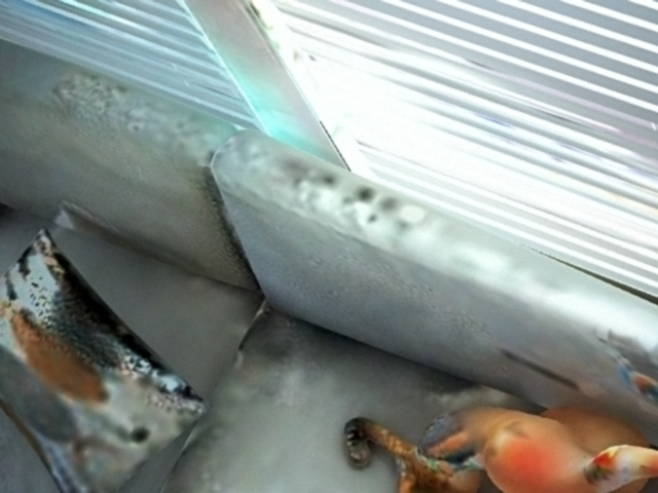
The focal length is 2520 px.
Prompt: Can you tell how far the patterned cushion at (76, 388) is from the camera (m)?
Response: 4.24 m

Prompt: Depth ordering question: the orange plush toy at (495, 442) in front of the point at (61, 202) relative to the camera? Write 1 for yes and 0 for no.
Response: 1

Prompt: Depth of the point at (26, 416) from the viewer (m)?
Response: 4.28 m

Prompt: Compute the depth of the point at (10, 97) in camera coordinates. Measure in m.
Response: 4.30 m

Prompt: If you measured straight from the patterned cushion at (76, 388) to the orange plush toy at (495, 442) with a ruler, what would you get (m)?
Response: 0.80 m

